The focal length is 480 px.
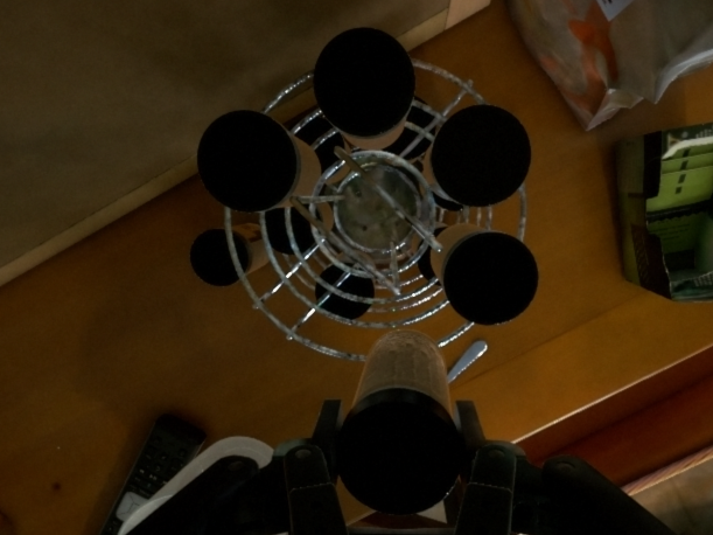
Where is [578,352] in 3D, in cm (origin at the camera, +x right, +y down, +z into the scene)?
(22.1, 8.4, 45.9)

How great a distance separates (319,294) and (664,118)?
35.1cm

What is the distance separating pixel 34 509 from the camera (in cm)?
52.5

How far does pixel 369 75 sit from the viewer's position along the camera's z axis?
0.695 ft

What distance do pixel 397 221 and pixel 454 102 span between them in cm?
16.0

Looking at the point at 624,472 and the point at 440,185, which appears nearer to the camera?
the point at 440,185

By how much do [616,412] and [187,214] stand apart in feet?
2.231

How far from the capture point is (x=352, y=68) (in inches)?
8.34

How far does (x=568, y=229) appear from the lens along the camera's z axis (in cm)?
44.3

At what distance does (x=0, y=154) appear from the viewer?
0.270m

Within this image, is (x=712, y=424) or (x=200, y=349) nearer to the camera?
(x=200, y=349)

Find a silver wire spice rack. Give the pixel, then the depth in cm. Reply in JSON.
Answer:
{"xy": [370, 210], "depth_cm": 44.3}

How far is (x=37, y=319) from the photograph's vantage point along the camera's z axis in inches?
19.38

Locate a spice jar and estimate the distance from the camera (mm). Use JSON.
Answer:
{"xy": [251, 154], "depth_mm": 221}

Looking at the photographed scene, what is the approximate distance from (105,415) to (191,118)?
1.089 feet

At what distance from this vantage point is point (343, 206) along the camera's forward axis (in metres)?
0.444

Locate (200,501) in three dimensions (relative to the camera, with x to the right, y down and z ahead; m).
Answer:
(-0.039, 0.060, 0.122)

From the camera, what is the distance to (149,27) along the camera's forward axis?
0.230 m

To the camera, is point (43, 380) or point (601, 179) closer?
point (601, 179)
